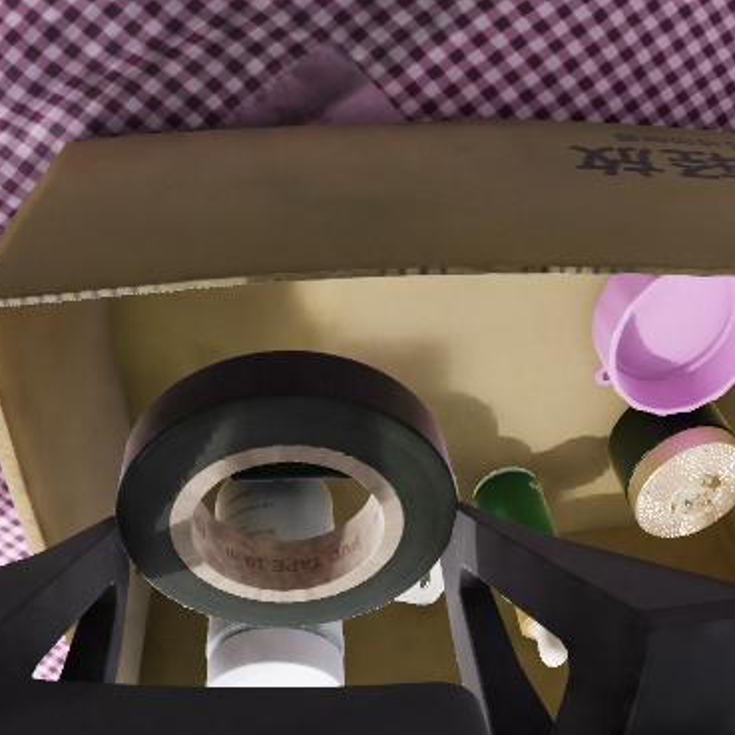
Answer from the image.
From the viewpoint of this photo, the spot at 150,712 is 0.07 m away.
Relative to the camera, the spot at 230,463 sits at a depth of 0.13 m.
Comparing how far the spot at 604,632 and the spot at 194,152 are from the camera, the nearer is the spot at 604,632.
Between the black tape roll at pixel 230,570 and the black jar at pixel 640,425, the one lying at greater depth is the black jar.
